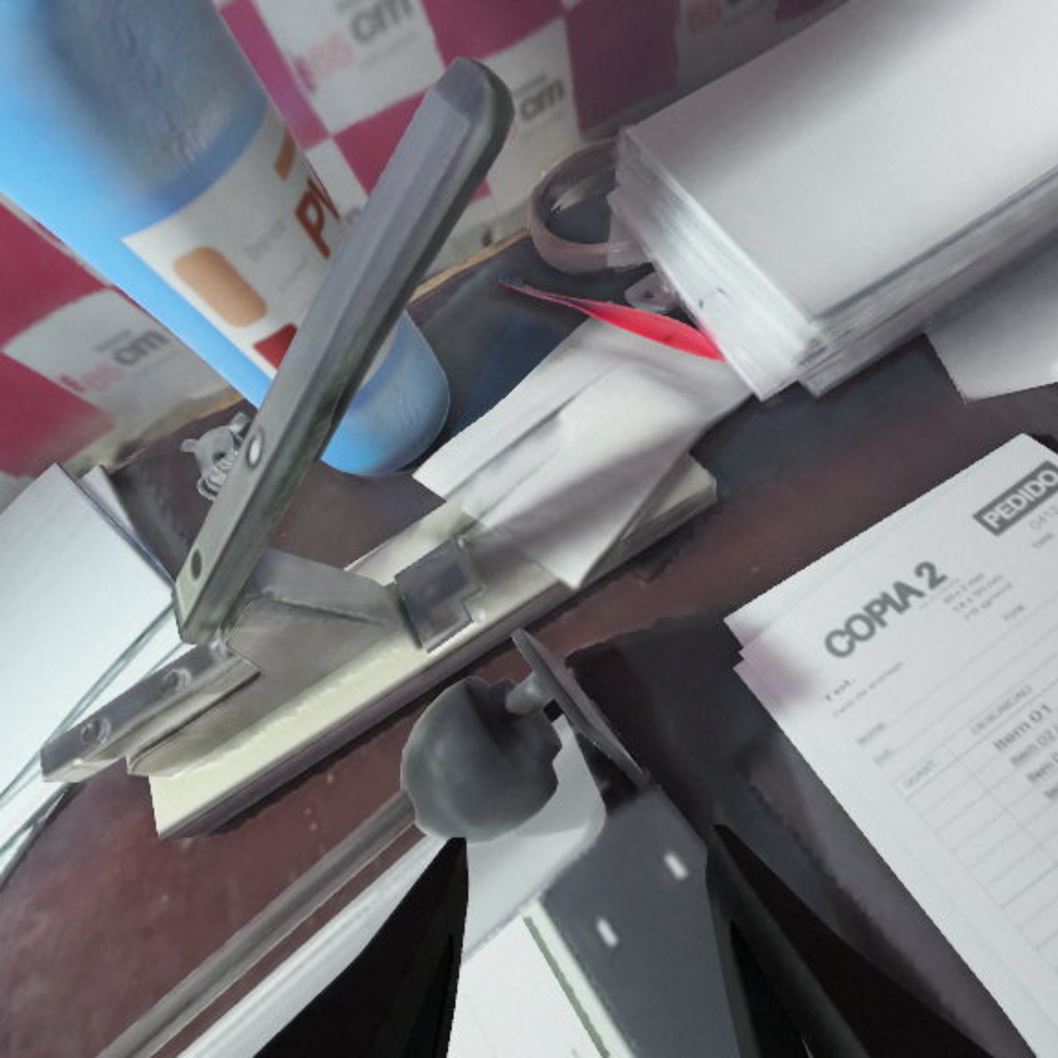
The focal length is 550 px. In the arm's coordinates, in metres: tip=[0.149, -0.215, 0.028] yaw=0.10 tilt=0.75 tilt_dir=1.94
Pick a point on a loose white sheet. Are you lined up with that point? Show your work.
Loose white sheet: pixel (548, 447)
Going straight down, the gripper lands at: (635, 823)
Offset right in the image ≈ -0.032 m
Offset up in the image ≈ 0.146 m
Image right, in the arm's axes = (cos(yaw), sin(yaw)) = (cos(0.10), sin(0.10)) = (0.995, 0.100)
Image up, in the arm's axes = (-sin(yaw), cos(yaw)) = (-0.100, 0.995)
Move = offset right × image right + offset up × image up = -0.032 × (0.995, 0.100) + 0.146 × (-0.100, 0.995) = (-0.046, 0.142) m
Goal = tip + move = (0.149, -0.215) + (-0.046, 0.142) = (0.103, -0.073) m
Length of the move = √((-0.046)² + 0.142²) = 0.149 m
Lined up (within 0.02 m)? 0.149 ≥ 0.02, so no
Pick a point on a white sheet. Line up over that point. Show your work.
White sheet: pixel (1024, 333)
Going straight down, the gripper lands at: (635, 823)
Offset right in the image ≈ 0.169 m
Offset up in the image ≈ 0.182 m
Image right, in the arm's axes = (cos(yaw), sin(yaw)) = (cos(0.10), sin(0.10)) = (0.995, 0.100)
Image up, in the arm's axes = (-sin(yaw), cos(yaw)) = (-0.100, 0.995)
Move = offset right × image right + offset up × image up = 0.169 × (0.995, 0.100) + 0.182 × (-0.100, 0.995) = (0.150, 0.198) m
Goal = tip + move = (0.149, -0.215) + (0.150, 0.198) = (0.299, -0.017) m
Length of the move = √(0.150² + 0.198²) = 0.248 m
Already lined up (within 0.02 m)? 0.248 ≥ 0.02, so no
